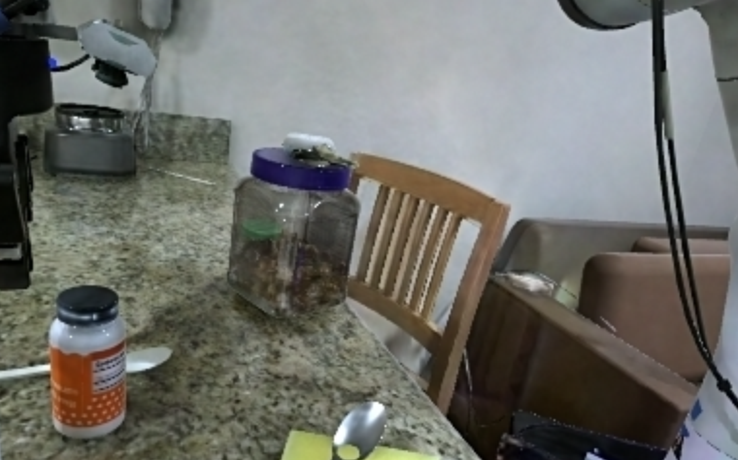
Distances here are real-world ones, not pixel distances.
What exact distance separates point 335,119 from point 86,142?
0.634 meters

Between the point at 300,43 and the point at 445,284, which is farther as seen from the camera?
the point at 445,284

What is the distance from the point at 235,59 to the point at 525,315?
3.332ft

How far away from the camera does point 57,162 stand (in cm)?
98.9

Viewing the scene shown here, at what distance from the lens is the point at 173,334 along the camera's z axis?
54.7 centimetres

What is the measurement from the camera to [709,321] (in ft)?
5.638

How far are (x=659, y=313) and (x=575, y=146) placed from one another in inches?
22.27

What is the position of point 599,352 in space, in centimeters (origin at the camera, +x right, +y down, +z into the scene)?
(55.0, 29.9, 134.6)

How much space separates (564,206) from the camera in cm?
187.9

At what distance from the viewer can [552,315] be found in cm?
151.9

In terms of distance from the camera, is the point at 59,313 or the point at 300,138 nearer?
the point at 59,313

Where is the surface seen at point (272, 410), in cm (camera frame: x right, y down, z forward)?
(-8.3, 15.5, 45.8)

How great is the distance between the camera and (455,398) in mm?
1832

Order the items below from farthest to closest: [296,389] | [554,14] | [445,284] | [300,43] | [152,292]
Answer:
[445,284] > [554,14] > [300,43] > [152,292] > [296,389]

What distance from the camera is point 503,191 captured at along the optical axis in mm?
1754

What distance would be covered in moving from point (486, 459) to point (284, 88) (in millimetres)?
1232

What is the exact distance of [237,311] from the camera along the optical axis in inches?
24.42
